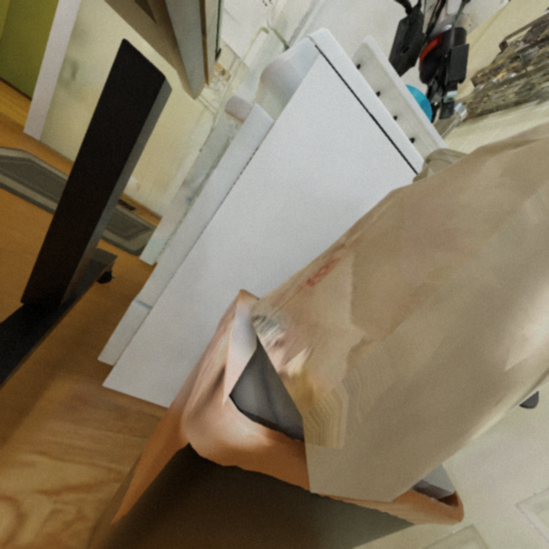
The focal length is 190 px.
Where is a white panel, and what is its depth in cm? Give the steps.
Location: (212, 141)
Edge pixels: (139, 258), (274, 32)
Apparent size = sqrt((274 - 139)^2 + (258 - 32)^2) = 263 px
Real size: about 112.9 cm
Distance = focal length * real size / apparent size = 190 * 112.9 / 263 = 81.6 cm
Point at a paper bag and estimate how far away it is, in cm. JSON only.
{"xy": [459, 352], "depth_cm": 13.1}
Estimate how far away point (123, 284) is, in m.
0.868
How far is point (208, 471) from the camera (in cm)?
16.6
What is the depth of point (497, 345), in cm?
14.1
